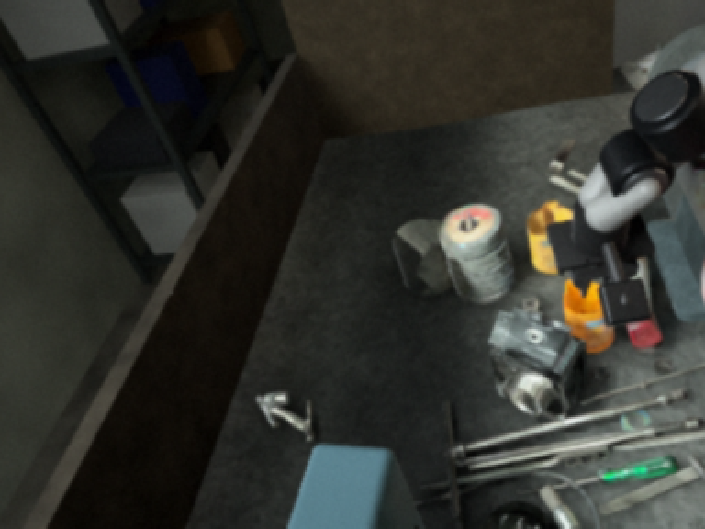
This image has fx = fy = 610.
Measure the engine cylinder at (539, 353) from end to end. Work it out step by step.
Actual span: about 12.3 cm
Endpoints: (520, 411), (552, 319)
Apparent span = sqrt((552 - 520)^2 + (411 - 319)^2) = 97 px
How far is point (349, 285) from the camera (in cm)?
102.5
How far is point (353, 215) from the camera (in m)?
1.173
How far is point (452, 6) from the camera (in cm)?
118.6
